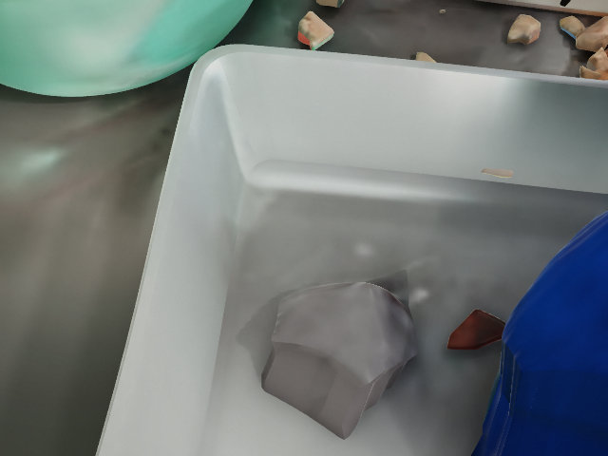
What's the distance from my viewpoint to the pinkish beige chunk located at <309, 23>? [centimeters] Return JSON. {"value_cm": 51.5}
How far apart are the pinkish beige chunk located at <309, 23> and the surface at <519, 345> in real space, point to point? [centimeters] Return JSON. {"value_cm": 28.7}
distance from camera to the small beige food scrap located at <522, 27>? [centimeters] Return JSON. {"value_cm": 51.5}
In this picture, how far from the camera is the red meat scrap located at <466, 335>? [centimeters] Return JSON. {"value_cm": 39.9}
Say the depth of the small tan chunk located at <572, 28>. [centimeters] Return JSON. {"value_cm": 51.7}
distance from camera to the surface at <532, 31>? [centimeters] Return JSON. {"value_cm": 51.2}
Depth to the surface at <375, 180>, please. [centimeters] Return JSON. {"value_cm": 45.9}
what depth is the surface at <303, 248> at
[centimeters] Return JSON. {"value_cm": 43.6}
